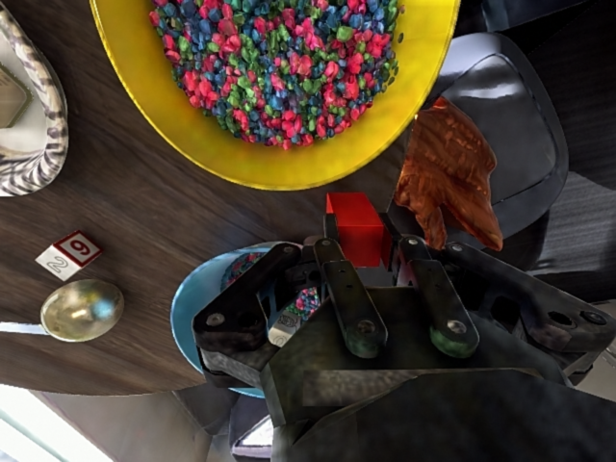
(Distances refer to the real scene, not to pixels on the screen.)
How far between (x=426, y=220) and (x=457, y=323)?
0.69 metres

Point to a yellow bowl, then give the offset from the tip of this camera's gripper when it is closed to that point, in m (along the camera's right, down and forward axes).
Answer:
(150, 75), offset (-0.121, -0.086, -0.022)

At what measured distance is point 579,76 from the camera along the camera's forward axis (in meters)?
1.06

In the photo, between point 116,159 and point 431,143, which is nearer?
point 116,159

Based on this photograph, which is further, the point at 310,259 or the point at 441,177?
the point at 441,177

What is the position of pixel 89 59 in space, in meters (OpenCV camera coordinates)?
(-0.159, -0.126, 0.191)

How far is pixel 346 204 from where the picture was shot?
0.587 ft

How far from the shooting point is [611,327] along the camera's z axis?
7.8 centimetres

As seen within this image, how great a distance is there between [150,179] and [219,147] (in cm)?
10.2

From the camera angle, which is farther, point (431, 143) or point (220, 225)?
point (431, 143)

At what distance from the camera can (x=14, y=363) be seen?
1.147ft

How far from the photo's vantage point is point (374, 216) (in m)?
0.16

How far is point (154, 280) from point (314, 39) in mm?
270

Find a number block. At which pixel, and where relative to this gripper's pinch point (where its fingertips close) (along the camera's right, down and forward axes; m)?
(62, 265), offset (-0.254, 0.034, 0.066)

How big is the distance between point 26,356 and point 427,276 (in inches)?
19.83

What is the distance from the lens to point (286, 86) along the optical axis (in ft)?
0.56

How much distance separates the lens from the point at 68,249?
237 mm

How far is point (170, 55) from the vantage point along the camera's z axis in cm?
15.3

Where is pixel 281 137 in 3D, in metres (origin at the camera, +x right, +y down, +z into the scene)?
(-0.018, -0.064, 0.179)
